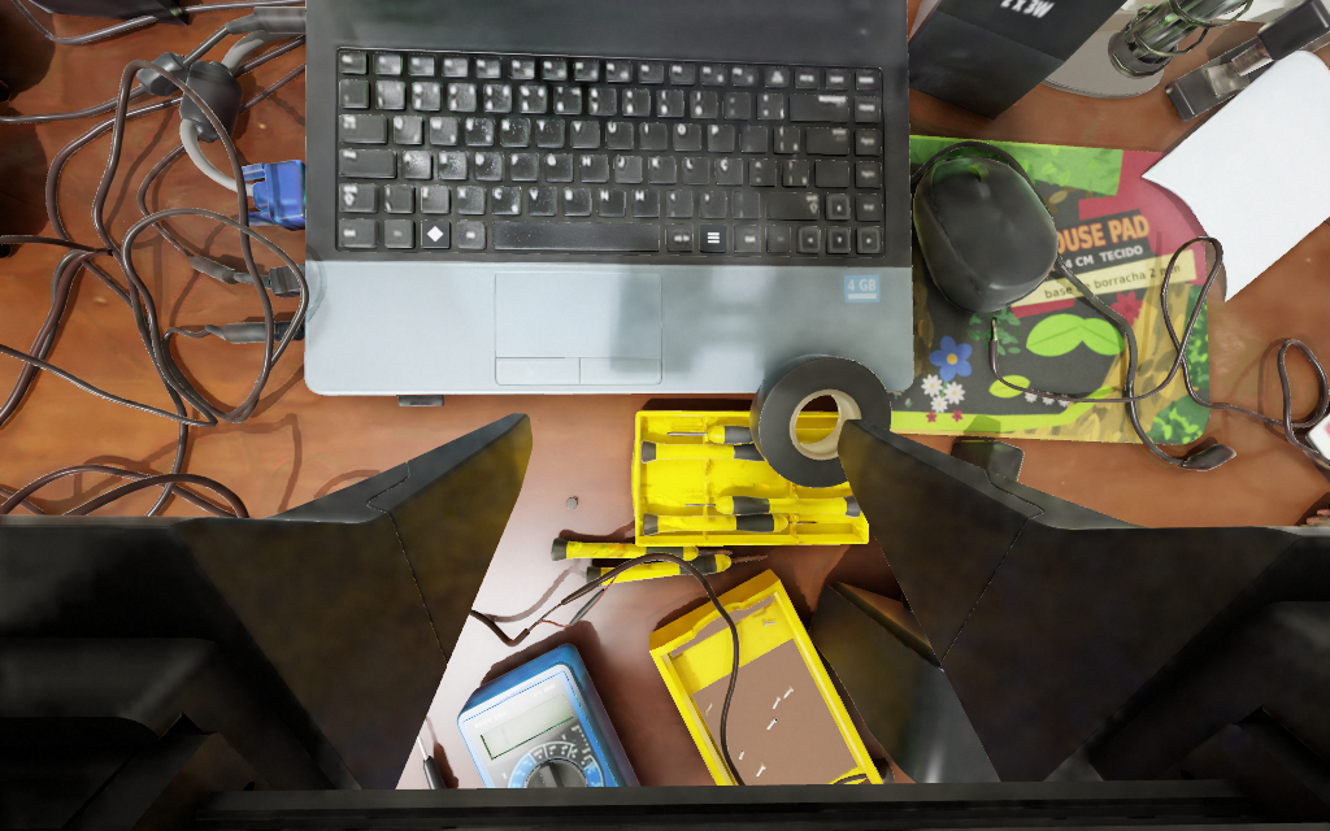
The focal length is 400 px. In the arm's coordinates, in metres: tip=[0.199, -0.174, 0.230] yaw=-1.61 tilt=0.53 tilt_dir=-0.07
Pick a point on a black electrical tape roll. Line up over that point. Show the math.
Black electrical tape roll: pixel (844, 379)
Spot straight below the gripper: (663, 433)
Offset right in the image ≈ 0.092 m
Offset up in the image ≈ 0.030 m
Image right, in the arm's axes = (cos(yaw), sin(yaw)) = (cos(-1.61), sin(-1.61)) = (-0.039, -0.999)
Image up, in the arm's axes = (-sin(yaw), cos(yaw)) = (0.999, -0.039)
Move = offset right · image right + offset up · image up = 0.092 · (-0.039, -0.999) + 0.030 · (0.999, -0.039) = (0.026, -0.093) m
Target = tip + move = (0.199, -0.174) + (0.026, -0.093) = (0.225, -0.267) m
Distance to move = √(0.026² + (-0.093)²) = 0.097 m
Lined up already (within 0.02 m)? 0.097 ≥ 0.02, so no
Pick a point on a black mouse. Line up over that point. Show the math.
Black mouse: pixel (1000, 240)
Spot straight below the gripper: (663, 433)
Offset right in the image ≈ 0.188 m
Offset up in the image ≈ 0.112 m
Image right, in the arm's axes = (cos(yaw), sin(yaw)) = (cos(-1.61), sin(-1.61)) = (-0.039, -0.999)
Image up, in the arm's axes = (-sin(yaw), cos(yaw)) = (0.999, -0.039)
Move = offset right · image right + offset up · image up = 0.188 · (-0.039, -0.999) + 0.112 · (0.999, -0.039) = (0.105, -0.192) m
Target = tip + move = (0.199, -0.174) + (0.105, -0.192) = (0.304, -0.366) m
Distance to move = √(0.105² + (-0.192)²) = 0.219 m
Lined up already (within 0.02 m)? 0.219 ≥ 0.02, so no
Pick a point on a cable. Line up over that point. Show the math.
Cable: pixel (1213, 452)
Spot straight below the gripper: (663, 433)
Offset right in the image ≈ 0.352 m
Offset up in the image ≈ -0.006 m
Image right, in the arm's axes = (cos(yaw), sin(yaw)) = (cos(-1.61), sin(-1.61)) = (-0.039, -0.999)
Image up, in the arm's axes = (-sin(yaw), cos(yaw)) = (0.999, -0.039)
Move = offset right · image right + offset up · image up = 0.352 · (-0.039, -0.999) + (-0.006) · (0.999, -0.039) = (-0.020, -0.351) m
Target = tip + move = (0.199, -0.174) + (-0.020, -0.351) = (0.179, -0.525) m
Distance to move = √((-0.020)² + (-0.351)²) = 0.352 m
Lined up already (within 0.02 m)? 0.352 ≥ 0.02, so no
